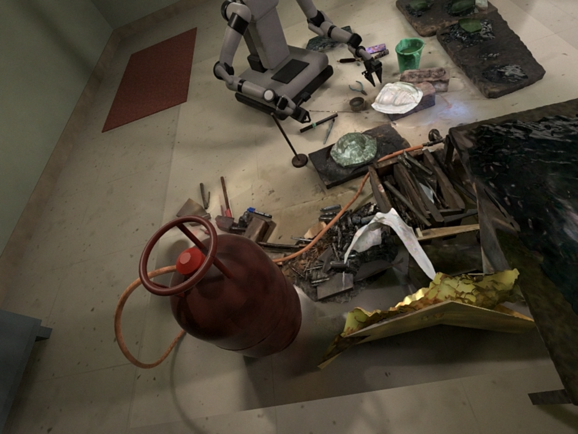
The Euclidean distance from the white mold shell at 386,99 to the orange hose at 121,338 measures 151.4cm.
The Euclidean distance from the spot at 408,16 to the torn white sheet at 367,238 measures 170.8cm.
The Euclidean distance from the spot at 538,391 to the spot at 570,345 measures 26.5cm.
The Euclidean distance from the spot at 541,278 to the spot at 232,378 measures 105.0cm.
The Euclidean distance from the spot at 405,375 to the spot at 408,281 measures 32.1cm.
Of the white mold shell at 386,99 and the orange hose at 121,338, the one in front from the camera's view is the orange hose.
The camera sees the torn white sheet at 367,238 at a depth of 119.1cm.
